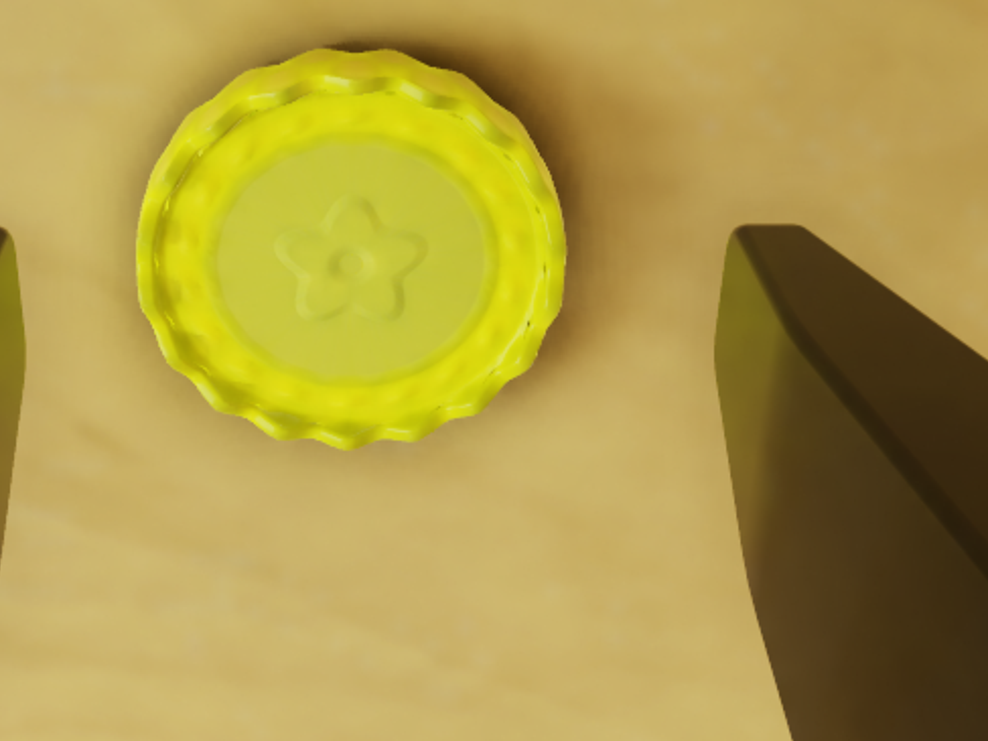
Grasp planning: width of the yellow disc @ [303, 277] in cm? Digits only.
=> 3.1
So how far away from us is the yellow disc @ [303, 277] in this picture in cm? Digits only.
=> 13.7
